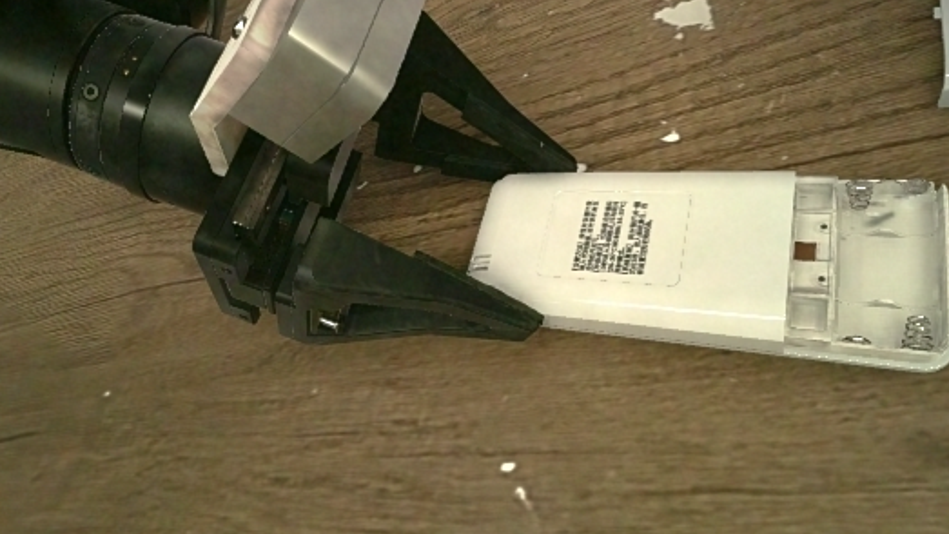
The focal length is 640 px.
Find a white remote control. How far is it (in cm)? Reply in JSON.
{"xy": [733, 278], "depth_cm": 17.6}
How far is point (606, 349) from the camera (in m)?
0.20
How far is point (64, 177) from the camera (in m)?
0.40
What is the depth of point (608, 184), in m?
0.21
